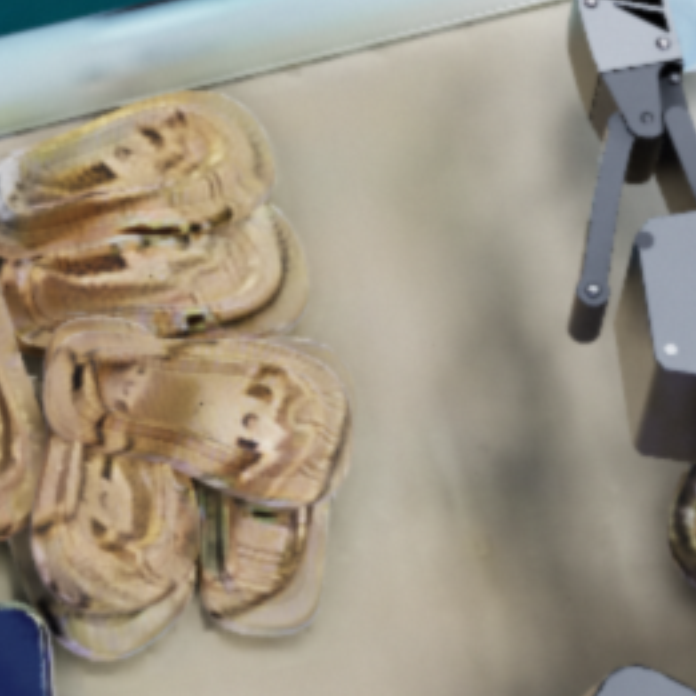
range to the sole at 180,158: 5.8ft
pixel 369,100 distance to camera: 5.9ft
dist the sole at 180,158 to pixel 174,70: 0.1ft
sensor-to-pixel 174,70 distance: 5.9ft
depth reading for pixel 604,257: 5.4ft
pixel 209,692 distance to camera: 5.7ft
